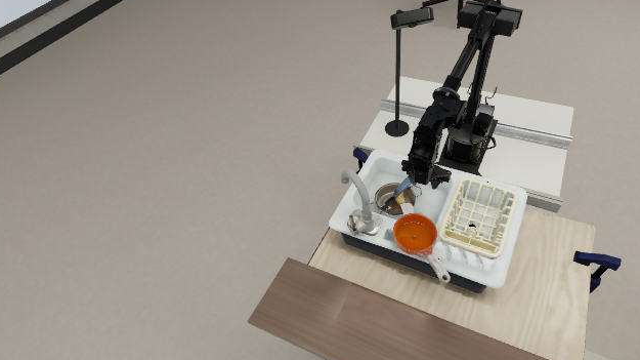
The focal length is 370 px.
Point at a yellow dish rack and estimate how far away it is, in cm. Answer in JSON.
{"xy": [451, 238], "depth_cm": 78.4}
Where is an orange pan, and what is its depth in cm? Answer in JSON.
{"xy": [408, 234], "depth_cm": 80.1}
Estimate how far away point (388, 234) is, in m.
0.84
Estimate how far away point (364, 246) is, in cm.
85.5
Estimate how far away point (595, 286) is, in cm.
85.2
